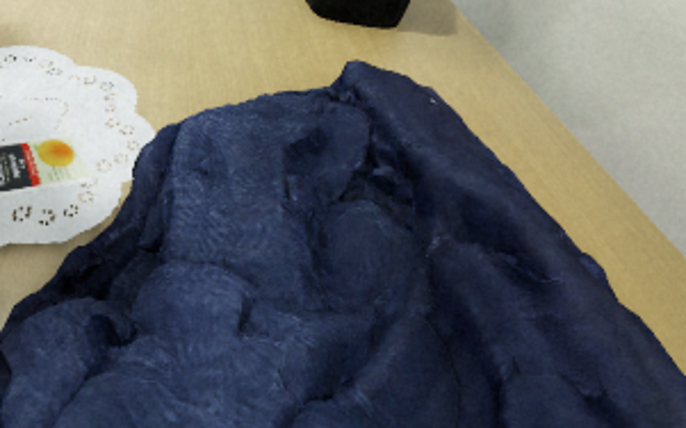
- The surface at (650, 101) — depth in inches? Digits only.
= 21.8
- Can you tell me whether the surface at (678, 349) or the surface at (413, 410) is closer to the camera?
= surface at (413, 410)
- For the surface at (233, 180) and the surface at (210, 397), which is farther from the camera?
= surface at (233, 180)
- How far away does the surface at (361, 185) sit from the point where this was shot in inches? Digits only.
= 13.7
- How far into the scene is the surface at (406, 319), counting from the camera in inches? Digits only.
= 12.0
